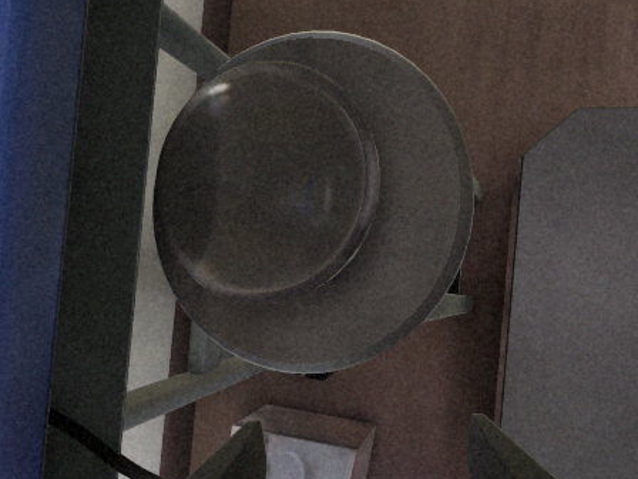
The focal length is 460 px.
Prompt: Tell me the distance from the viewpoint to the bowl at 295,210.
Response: 32.4 cm.

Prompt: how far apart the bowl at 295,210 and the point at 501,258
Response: 60.0 cm.

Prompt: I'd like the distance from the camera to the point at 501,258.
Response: 80.9 cm.

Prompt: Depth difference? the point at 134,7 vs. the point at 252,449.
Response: 17.5 cm.

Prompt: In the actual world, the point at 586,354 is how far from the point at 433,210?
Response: 38.0 cm.

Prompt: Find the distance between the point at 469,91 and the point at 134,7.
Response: 71.2 cm.

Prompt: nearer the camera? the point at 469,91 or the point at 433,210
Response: The point at 433,210.

